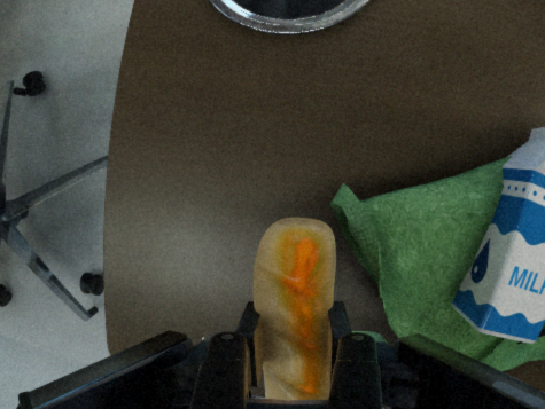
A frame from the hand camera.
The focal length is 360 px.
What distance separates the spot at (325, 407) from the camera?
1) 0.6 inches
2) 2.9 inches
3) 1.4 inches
2) 2.9 inches
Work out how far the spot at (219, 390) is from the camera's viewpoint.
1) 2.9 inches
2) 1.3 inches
1) 2.9 inches
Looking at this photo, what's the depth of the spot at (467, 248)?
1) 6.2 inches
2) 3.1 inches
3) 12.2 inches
1) 6.2 inches
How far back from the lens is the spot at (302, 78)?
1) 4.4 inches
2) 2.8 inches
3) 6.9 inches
3) 6.9 inches
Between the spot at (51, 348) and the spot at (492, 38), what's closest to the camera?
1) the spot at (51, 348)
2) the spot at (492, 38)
2) the spot at (492, 38)
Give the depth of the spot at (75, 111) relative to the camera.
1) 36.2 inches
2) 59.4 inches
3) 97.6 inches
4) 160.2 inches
1) 36.2 inches
